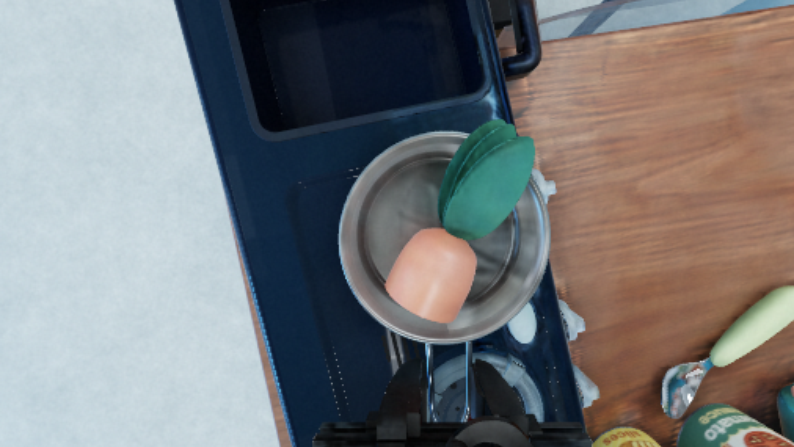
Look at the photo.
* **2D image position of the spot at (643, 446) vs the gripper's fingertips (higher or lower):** lower
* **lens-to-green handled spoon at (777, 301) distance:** 25.3 cm
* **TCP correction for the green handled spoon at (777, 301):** 25.3 cm right / 1.6 cm up
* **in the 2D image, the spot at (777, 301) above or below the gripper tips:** above
